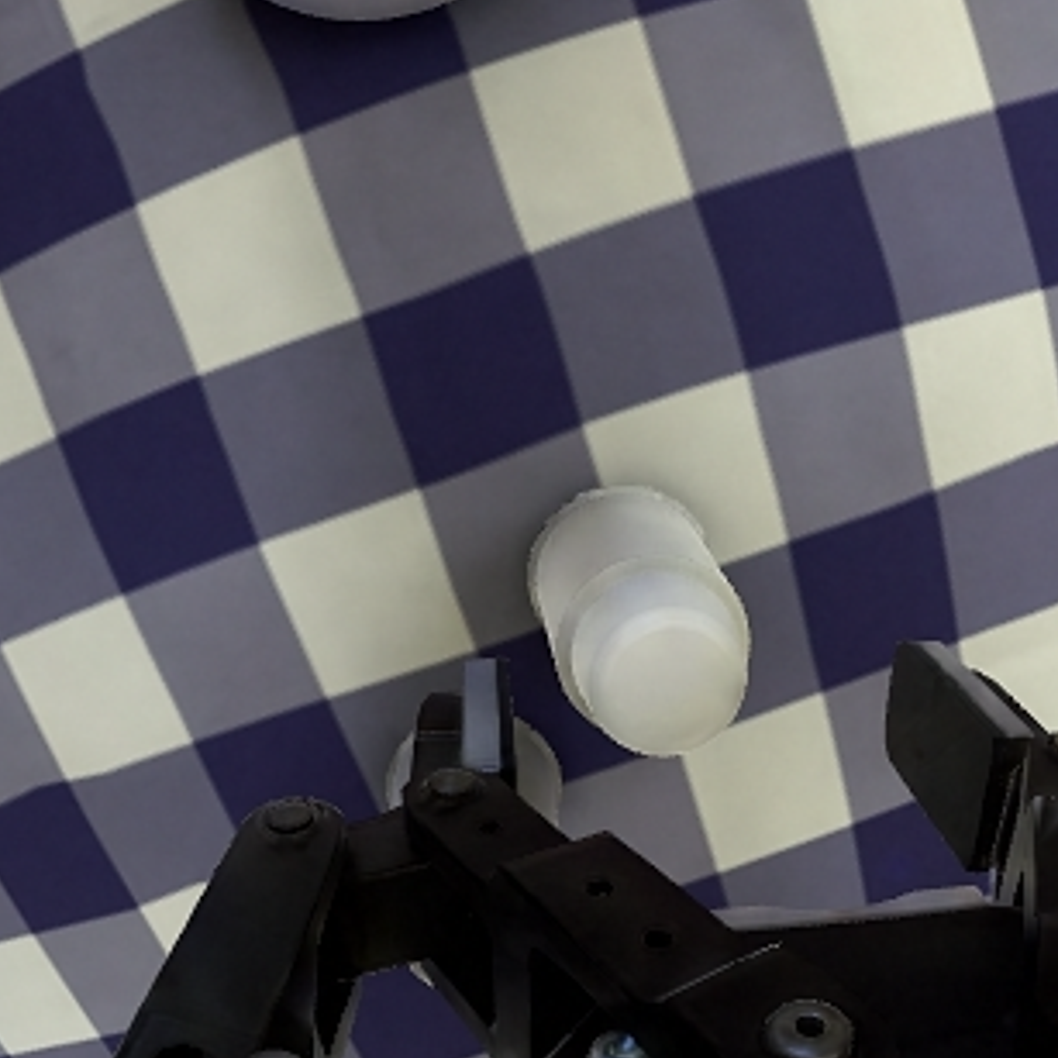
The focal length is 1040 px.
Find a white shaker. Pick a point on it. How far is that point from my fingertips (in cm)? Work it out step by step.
Where the fingertips would meet: at (700, 689), depth: about 16.8 cm
White shaker: at (646, 597), depth: about 18.5 cm
Ahead = object depth - fingertip depth = 18.5 - 16.8 = 1.7 cm
Right of the fingertips: about -0.6 cm
Down from the fingertips: about -1.6 cm
Total distance = sqrt(ahead^2 + right^2 + down^2) = sqrt(1.7^2 + (-0.6)^2 + (-1.6)^2) = 2.4 cm
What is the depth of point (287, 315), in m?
0.23
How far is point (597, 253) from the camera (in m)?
0.22
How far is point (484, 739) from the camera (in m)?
0.13
